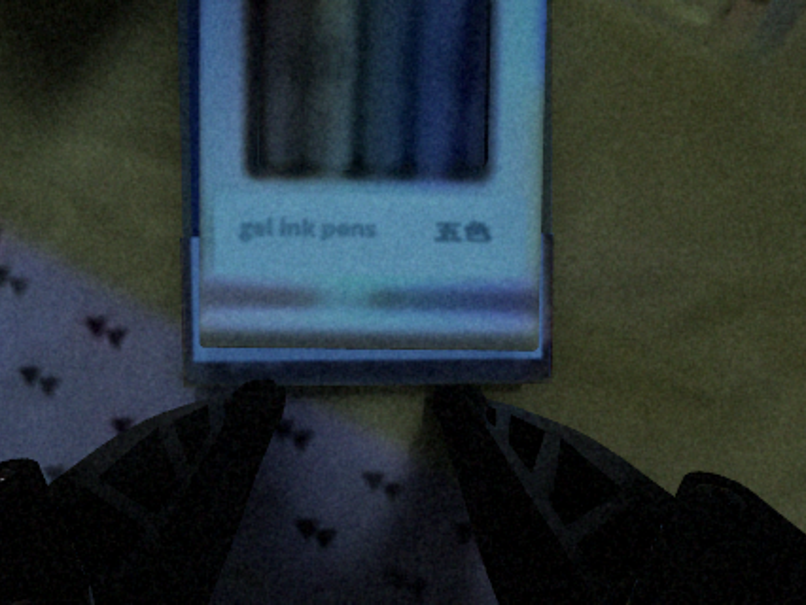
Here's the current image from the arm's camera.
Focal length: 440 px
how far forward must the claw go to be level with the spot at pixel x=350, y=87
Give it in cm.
0.6 centimetres
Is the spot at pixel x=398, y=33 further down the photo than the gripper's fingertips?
no
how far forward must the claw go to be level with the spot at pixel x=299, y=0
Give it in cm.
1.0 centimetres
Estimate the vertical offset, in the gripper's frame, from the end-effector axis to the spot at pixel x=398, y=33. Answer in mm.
93 millimetres up
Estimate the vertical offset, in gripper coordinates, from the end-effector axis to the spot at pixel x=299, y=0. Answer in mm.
100 millimetres up
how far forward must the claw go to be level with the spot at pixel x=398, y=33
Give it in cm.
0.9 centimetres
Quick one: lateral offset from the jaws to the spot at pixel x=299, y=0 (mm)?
12 millimetres left
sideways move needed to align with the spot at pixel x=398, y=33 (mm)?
11 millimetres right
